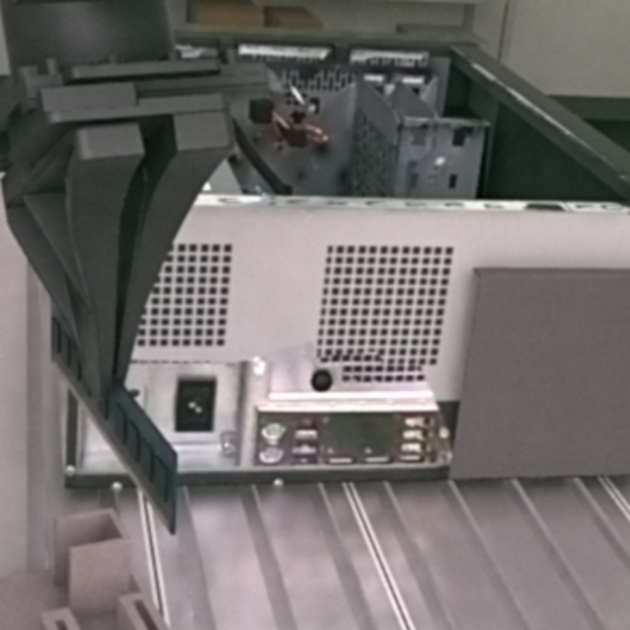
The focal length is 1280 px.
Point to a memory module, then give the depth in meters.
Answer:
(146, 468), 0.429 meters

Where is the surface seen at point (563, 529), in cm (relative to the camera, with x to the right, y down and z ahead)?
(14.0, 12.1, 74.3)

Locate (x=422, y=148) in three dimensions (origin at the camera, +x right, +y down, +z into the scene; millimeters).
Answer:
(82, -127, 970)

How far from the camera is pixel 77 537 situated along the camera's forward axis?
62.9 centimetres

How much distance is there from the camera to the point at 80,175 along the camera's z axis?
38.2 cm

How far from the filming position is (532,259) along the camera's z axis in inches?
28.52

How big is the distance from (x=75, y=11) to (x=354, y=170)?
68.8 cm

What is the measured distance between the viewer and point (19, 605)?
2.034ft

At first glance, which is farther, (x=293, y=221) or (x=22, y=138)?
(x=293, y=221)

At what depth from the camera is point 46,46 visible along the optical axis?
40.3cm

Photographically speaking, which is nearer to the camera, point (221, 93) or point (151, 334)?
point (221, 93)

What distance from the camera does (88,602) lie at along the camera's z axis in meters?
0.62

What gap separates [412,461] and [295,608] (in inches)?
5.74

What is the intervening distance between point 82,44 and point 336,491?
408mm

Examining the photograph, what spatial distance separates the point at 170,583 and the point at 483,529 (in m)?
0.18

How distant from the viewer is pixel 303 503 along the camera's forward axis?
737 millimetres

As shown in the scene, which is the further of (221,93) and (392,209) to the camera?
(392,209)

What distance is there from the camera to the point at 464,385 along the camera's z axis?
0.73 m
